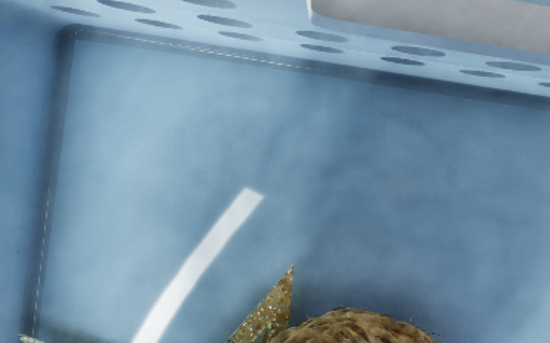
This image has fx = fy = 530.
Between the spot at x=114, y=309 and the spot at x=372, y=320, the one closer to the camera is the spot at x=372, y=320.
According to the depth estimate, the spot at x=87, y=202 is 12.6 cm from the camera.
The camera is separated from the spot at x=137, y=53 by 11.9 cm.
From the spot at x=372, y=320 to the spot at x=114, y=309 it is 6.1 cm.
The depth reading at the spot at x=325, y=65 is 11.5 cm.
